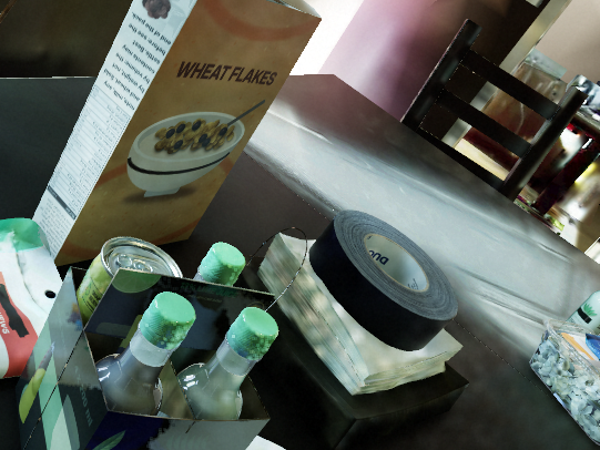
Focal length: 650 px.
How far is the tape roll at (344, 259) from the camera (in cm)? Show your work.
Real size ≈ 14.7 cm
Opposite edges: (328, 224), (437, 333)
Apparent size = √((437 − 328)² + (333 − 224)²) = 154 px
Depth = focal length × real size / apparent size = 650 × 14.7 / 154 = 62.0 cm
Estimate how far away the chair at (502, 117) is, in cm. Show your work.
Real size ≈ 40.8 cm
Opposite edges: (432, 70), (551, 149)
Apparent size = √((551 − 432)² + (149 − 70)²) = 143 px
Depth = focal length × real size / apparent size = 650 × 40.8 / 143 = 185.5 cm
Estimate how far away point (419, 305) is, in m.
0.622
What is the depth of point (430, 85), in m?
1.884
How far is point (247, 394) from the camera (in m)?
0.421
